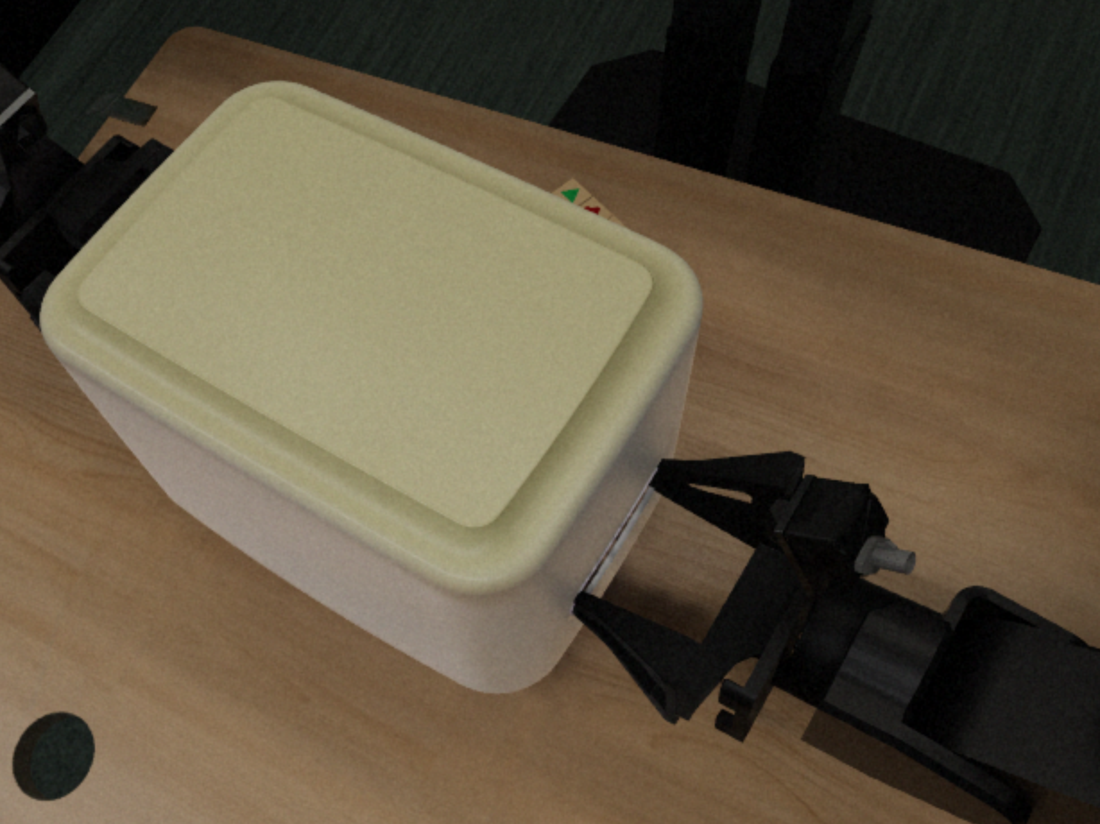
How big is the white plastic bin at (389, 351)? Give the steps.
Actual size ≈ 26.7 cm
Edge pixels: (123, 203), (648, 518)
Size in the image = √((648 - 123)² + (518 - 203)²) = 612 px
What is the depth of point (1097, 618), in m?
0.449
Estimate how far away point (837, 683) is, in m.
0.325
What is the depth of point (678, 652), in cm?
33.7
